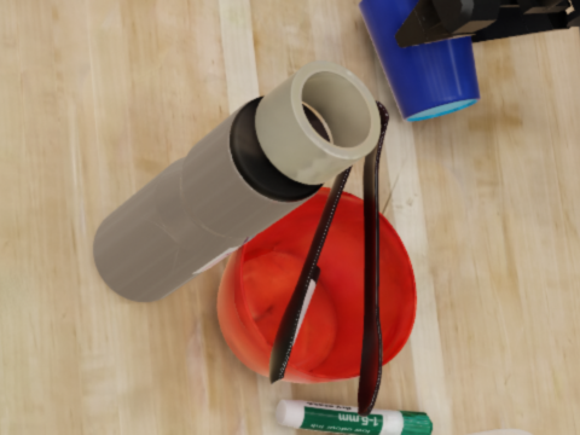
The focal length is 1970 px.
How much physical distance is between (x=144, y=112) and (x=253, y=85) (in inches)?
3.78

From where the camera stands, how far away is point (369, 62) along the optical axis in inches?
60.35

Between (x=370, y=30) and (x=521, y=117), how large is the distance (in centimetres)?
16.0

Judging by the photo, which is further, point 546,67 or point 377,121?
point 546,67

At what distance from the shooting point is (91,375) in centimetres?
134.0

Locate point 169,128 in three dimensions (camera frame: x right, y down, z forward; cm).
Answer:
(-8.7, -6.4, 143.0)

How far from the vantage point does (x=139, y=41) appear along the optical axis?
1.442 m

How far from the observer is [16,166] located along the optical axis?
4.474 ft

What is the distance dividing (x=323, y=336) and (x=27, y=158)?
251mm

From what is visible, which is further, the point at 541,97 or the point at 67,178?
the point at 541,97

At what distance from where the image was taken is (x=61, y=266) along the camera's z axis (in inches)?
53.36

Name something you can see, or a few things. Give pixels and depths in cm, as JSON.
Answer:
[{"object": "grey bottle", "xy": [173, 226], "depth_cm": 126.3}, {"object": "beige tape roll", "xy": [274, 135], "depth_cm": 116.4}]

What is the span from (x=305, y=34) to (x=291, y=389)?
0.284 m

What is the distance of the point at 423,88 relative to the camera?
4.863 feet

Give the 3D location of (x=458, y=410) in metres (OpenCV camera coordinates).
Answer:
(0.126, 0.144, 1.470)

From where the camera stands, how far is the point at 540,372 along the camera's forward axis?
4.972 ft

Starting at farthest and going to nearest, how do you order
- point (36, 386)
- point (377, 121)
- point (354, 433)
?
point (354, 433) > point (36, 386) > point (377, 121)

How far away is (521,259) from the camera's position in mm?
1541
